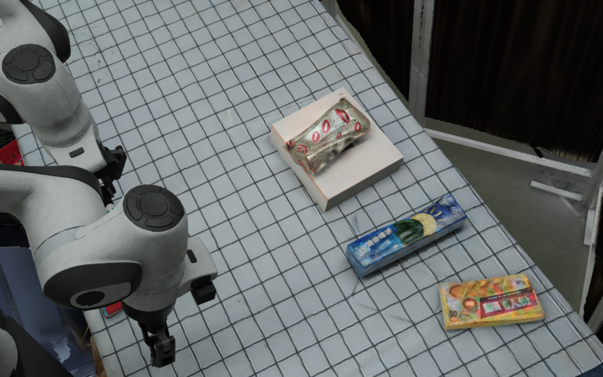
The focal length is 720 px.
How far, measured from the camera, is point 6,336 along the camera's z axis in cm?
120.7

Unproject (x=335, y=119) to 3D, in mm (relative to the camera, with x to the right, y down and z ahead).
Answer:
(64, -127, 1339)

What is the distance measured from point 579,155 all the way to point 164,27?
3.726 ft

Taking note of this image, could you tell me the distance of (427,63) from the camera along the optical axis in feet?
6.110

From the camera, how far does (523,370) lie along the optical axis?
1.139 metres

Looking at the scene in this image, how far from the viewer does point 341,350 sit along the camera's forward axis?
118.2cm

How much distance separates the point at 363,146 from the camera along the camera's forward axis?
4.413ft

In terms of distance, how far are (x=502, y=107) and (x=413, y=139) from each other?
61.6 cm

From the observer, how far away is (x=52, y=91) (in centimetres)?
100.0

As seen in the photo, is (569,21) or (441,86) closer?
(569,21)

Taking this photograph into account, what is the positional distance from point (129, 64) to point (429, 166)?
26.65 inches

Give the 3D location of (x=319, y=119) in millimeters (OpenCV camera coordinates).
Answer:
(34, -129, 1355)

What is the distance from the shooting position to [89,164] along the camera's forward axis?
1.080m

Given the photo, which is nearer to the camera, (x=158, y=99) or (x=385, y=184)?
(x=385, y=184)

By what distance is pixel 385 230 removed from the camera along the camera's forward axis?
1233 millimetres

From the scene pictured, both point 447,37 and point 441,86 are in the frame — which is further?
point 441,86

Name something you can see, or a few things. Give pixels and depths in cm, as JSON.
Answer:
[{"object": "foil bag", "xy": [334, 125], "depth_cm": 133.9}, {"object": "blue box", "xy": [394, 245], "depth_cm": 121.5}, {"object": "yellow snack box", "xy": [486, 308], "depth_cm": 117.9}]

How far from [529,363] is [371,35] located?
47.65 inches
